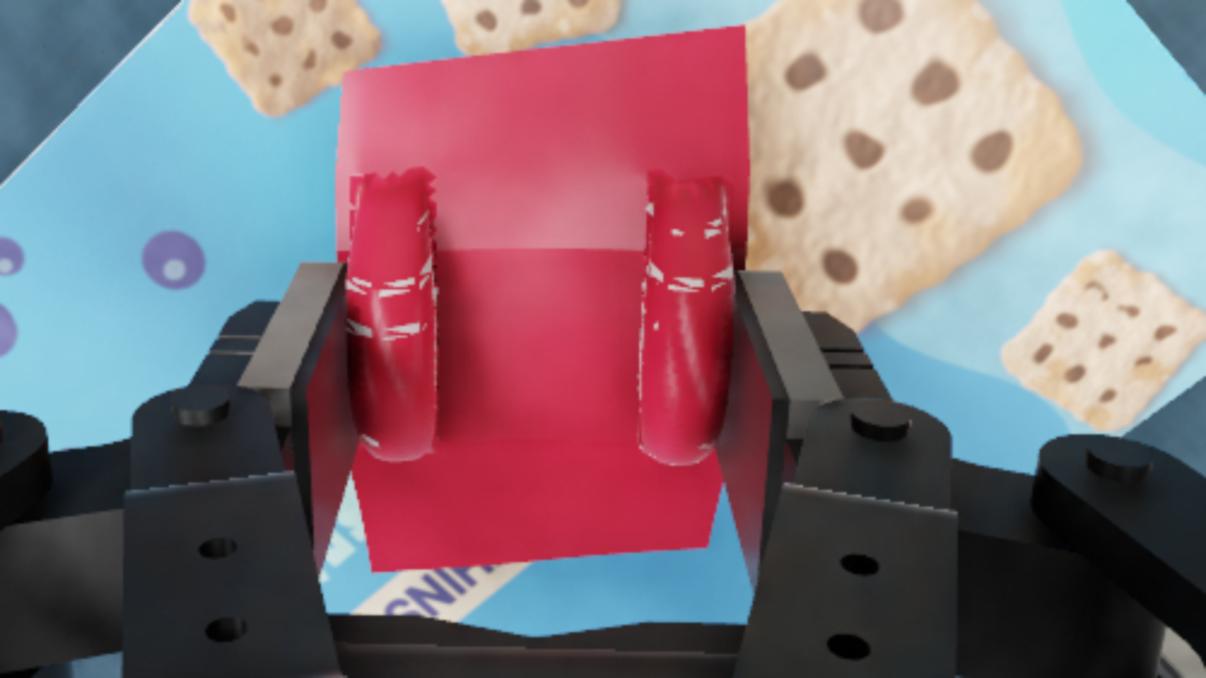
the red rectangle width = 4.2cm
